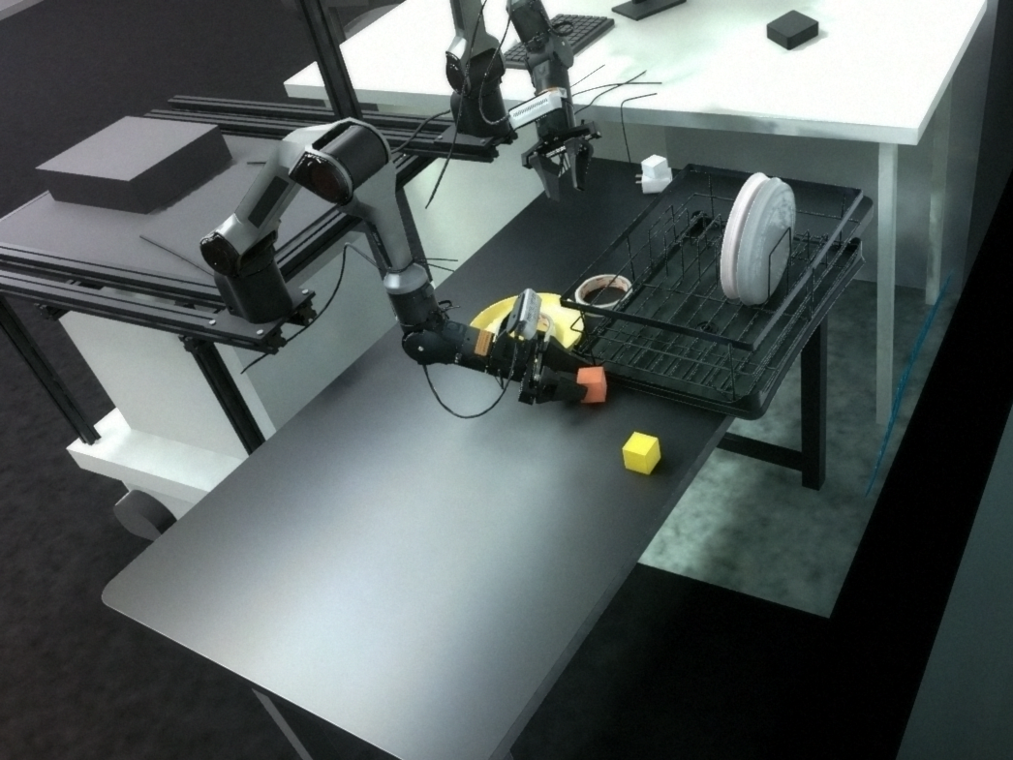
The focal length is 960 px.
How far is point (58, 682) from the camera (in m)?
1.96
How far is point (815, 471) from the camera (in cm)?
200.9
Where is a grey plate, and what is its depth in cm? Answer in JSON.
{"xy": [768, 217], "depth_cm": 132.9}
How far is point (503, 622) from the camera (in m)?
1.10
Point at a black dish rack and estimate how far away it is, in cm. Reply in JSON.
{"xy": [568, 304], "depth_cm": 131.7}
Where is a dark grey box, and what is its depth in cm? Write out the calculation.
Position in the image: (782, 32)
Opposite edges: (772, 40), (813, 18)
Size in the image = √((813 − 772)² + (40 − 18)²) = 47 px
Physical size ≈ 9.3 cm
Distance from the camera = focal length × physical size ÷ size in the image = 960 × 9.3 ÷ 47 = 190.0 cm
